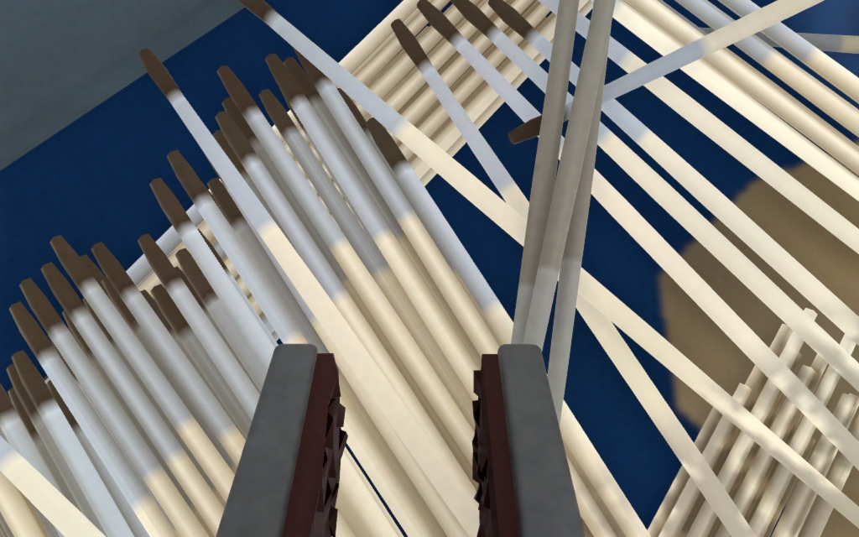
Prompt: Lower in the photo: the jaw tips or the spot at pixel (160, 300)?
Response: the jaw tips

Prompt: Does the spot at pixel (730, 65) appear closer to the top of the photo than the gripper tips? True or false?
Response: true

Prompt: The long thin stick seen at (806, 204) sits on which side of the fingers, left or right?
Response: right

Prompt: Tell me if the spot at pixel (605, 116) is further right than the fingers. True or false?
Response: true

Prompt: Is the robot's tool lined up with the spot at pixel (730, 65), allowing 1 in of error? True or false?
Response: false

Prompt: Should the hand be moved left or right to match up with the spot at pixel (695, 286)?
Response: right

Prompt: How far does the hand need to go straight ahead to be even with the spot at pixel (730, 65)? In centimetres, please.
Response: about 10.0 cm

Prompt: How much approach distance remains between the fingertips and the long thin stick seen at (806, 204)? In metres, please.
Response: about 0.083 m

